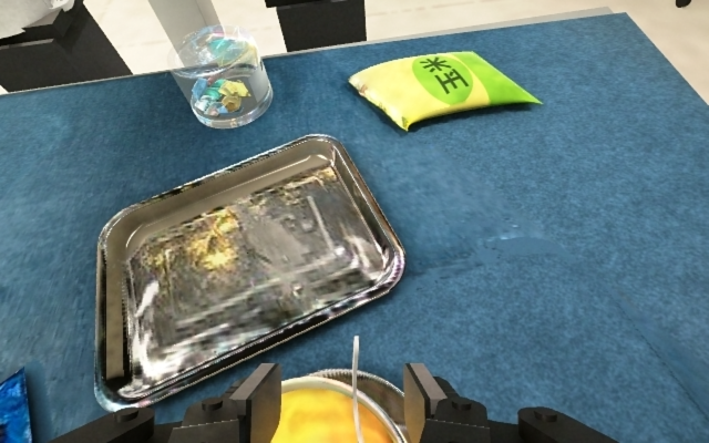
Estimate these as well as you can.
Report the depth difference of the silver tray at (174, 244) with respect to the white spoon at (359, 436). Use centimetres. Just the number. 16.9
What's the depth to the clear plastic jar at (226, 63)? Use centimetres. Just the number. 37.3
Depth to the yellow green snack bag at (464, 79), please. Use centimetres. Just the number. 38.6
Judging from the image, how far is the clear plastic jar at (226, 63) from the spot at (202, 408)? Use centimetres. Just the number. 37.0
From the camera's point of view, is the spot at (19, 274) more than 15cm away? Return a boolean. true
Which is farther away in this picture, the spot at (625, 341) or the spot at (182, 109)? spot at (182, 109)
The spot at (496, 339) — depth? Use centimetres. Just the number. 27.3
